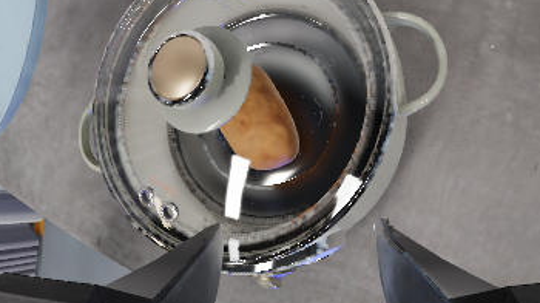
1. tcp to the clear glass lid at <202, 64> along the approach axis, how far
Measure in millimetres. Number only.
100
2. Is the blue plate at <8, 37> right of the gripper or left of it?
left
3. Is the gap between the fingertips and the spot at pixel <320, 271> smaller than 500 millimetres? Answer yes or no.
yes
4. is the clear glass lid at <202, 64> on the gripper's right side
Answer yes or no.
no
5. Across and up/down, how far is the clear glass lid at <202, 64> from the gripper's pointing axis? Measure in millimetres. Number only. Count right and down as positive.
-52, -48
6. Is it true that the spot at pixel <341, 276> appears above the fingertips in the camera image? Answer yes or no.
no
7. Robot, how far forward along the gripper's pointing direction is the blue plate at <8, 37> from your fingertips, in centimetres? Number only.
16.6
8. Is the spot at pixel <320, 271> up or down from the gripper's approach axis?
down
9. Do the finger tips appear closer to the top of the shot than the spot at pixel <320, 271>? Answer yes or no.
yes
